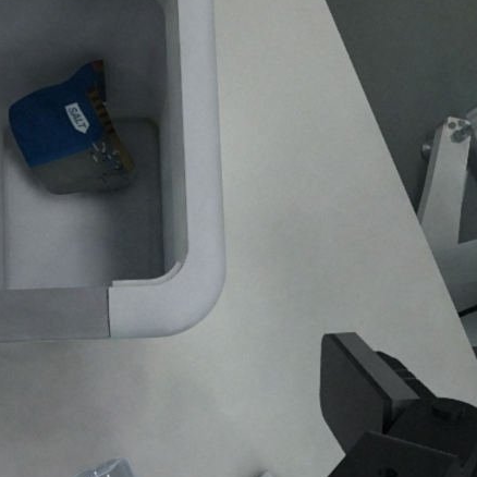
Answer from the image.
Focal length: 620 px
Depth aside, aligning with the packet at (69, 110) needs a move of 5.3 centimeters to the left and 5.7 centimeters up.
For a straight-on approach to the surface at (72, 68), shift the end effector 5.1 centimeters to the left and 9.2 centimeters up.
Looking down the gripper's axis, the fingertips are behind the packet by 40.8 centimeters.
